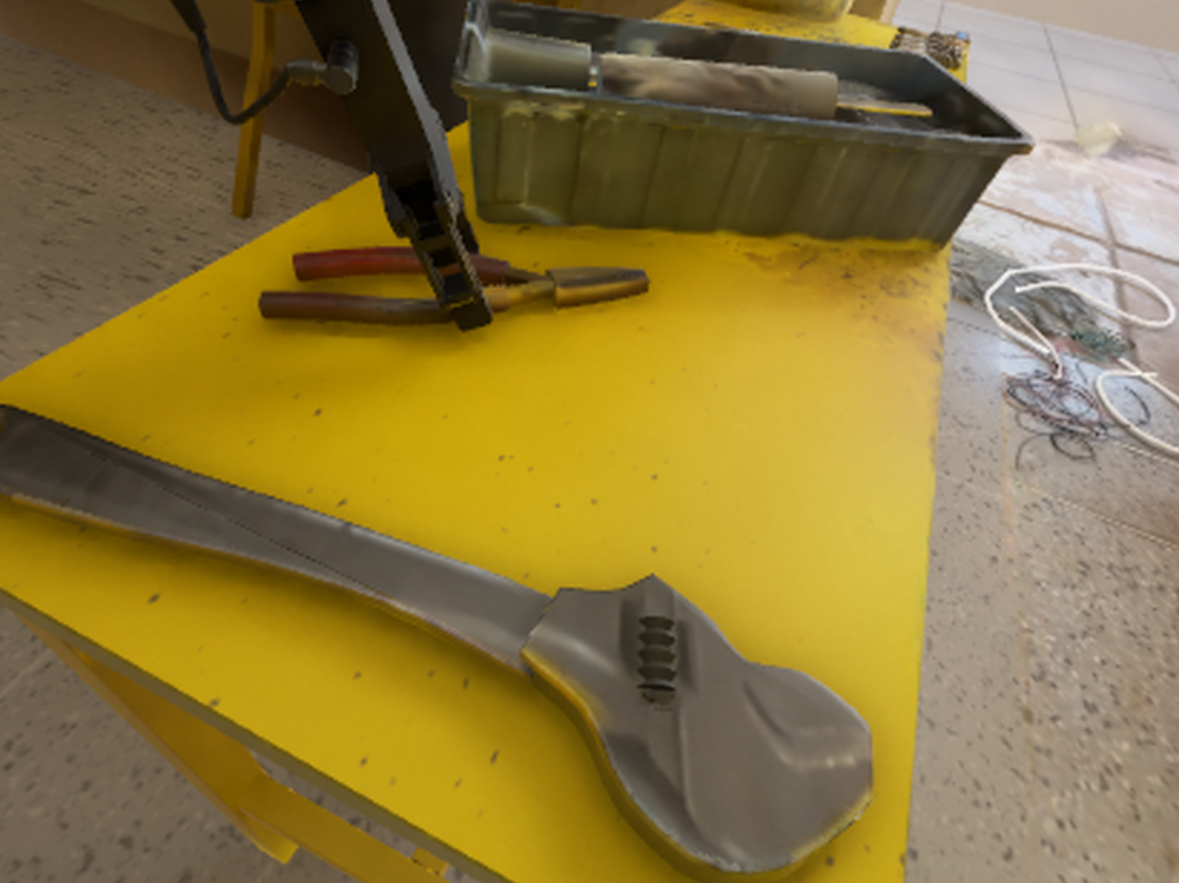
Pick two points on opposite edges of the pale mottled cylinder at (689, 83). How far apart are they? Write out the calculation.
Physical size ≈ 13.6 cm
Opposite edges: (597, 75), (837, 97)
Size in pixels = √((837 − 597)² + (97 − 75)²) = 241 px
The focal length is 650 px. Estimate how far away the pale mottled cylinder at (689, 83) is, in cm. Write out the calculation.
Depth = focal length × physical size ÷ size in pixels = 650 × 13.6 ÷ 241 = 36.7 cm
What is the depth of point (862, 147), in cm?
38.6
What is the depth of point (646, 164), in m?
0.388
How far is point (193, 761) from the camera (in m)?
0.426
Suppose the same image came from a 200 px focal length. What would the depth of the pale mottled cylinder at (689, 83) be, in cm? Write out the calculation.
Depth = focal length × physical size ÷ size in pixels = 200 × 13.6 ÷ 241 = 11.3 cm
